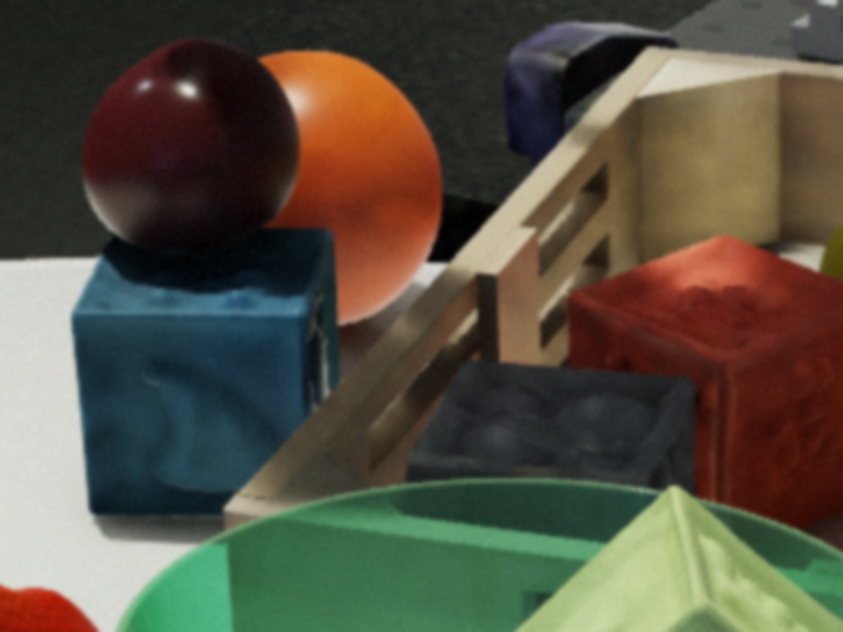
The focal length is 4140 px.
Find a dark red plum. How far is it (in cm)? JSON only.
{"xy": [214, 175], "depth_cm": 98.3}
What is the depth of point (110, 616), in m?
0.958
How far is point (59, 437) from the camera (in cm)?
104.1
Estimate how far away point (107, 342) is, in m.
0.980
